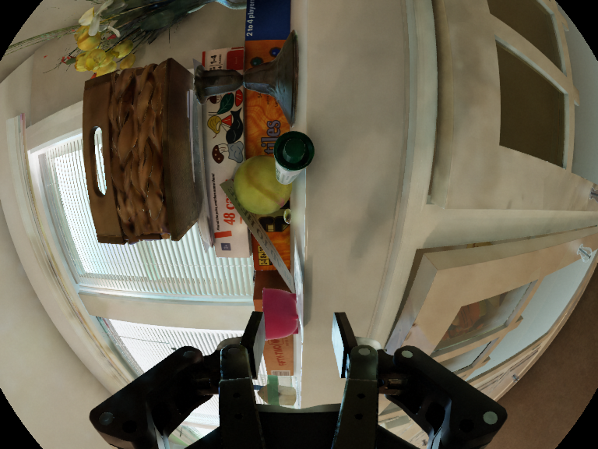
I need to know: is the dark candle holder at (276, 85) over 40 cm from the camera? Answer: No
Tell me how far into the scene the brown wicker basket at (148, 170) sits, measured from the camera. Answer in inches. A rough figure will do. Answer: 8 in
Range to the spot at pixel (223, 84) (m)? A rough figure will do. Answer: 0.18 m
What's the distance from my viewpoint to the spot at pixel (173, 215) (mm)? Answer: 211 mm
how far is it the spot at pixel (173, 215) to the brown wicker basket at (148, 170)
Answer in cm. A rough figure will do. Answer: 5 cm
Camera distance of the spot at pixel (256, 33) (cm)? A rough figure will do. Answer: 20 cm
